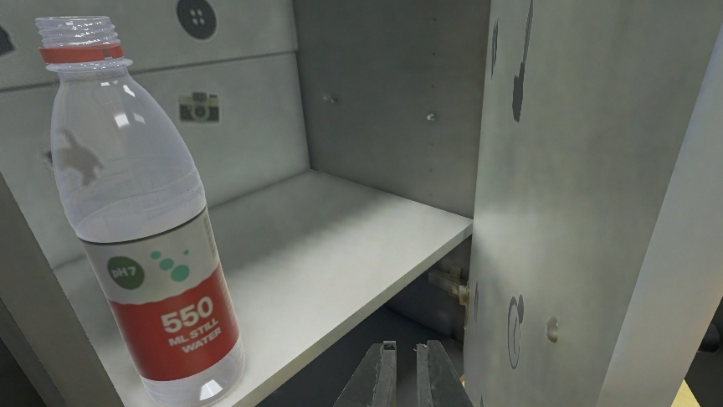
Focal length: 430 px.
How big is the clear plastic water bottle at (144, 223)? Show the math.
Physical size: about 21.3 cm
Endpoints: (58, 16), (218, 400)
Apparent size = sqrt((218 - 58)^2 + (400 - 16)^2) = 416 px
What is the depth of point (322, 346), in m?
0.330
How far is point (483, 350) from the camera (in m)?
0.328
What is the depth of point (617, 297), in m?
0.085
